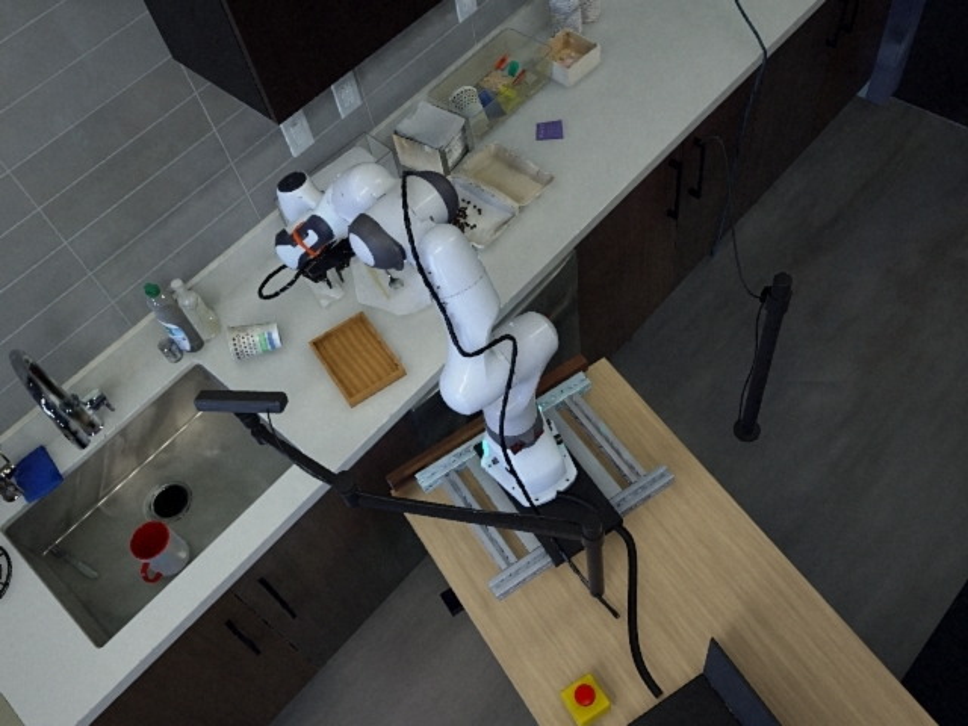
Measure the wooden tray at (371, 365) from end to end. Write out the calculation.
Physical span: about 13.2 cm
Endpoints: (332, 374), (379, 342)
Apparent span = sqrt((379 - 332)^2 + (374 - 342)^2) = 57 px
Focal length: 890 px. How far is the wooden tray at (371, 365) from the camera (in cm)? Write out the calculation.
Distance from the camera = focal length * physical span / apparent span = 890 * 13.2 / 57 = 206.1 cm
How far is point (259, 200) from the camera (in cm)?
220.8
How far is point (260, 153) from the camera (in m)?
2.132
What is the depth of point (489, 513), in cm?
162.1
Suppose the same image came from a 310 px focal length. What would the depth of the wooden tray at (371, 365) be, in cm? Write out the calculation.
Distance from the camera = focal length * physical span / apparent span = 310 * 13.2 / 57 = 71.8 cm
